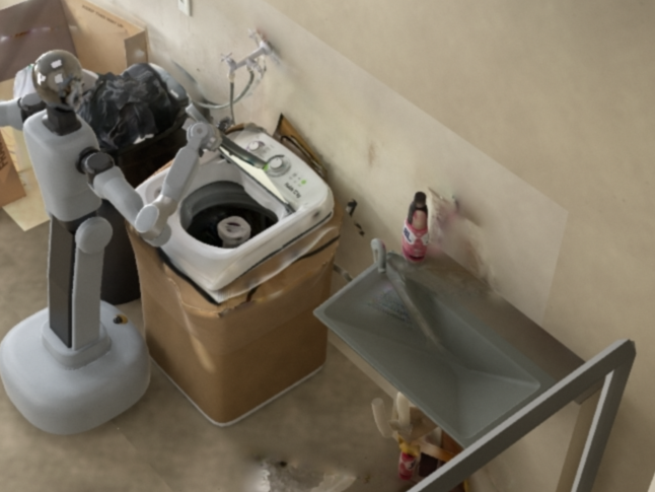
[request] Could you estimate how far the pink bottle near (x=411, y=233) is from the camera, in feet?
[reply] 13
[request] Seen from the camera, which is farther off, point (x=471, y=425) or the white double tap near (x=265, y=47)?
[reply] white double tap near (x=265, y=47)
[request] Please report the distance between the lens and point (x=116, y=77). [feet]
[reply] 16
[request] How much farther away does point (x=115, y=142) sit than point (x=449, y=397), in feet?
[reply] 3
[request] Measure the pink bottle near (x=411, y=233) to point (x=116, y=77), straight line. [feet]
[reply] 5
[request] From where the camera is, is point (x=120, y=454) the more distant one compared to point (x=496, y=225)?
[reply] yes
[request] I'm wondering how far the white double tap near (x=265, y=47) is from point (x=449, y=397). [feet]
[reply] 5
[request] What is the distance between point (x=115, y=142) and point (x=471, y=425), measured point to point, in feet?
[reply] 6
